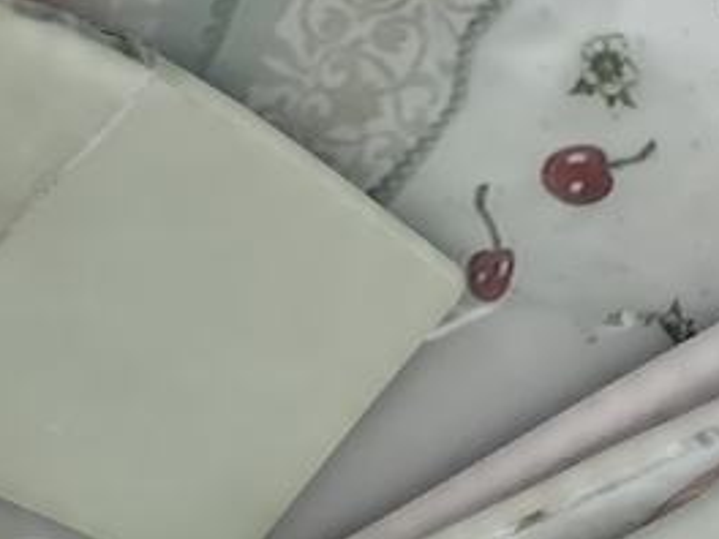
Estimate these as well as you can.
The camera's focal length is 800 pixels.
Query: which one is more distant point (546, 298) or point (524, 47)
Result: Point (546, 298) is further away.
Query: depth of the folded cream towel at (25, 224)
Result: Approximately 18.4 cm.
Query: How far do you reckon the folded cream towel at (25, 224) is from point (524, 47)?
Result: Roughly 13.4 cm in a straight line.
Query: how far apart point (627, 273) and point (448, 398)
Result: 6.8 cm
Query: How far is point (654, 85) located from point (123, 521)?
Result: Around 20.1 cm, point to point.
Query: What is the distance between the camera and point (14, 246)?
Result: I'd estimate 18.6 cm.
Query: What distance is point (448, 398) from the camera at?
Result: Around 24.2 cm.
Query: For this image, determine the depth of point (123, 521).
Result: Point (123, 521) sits about 22.5 cm away.
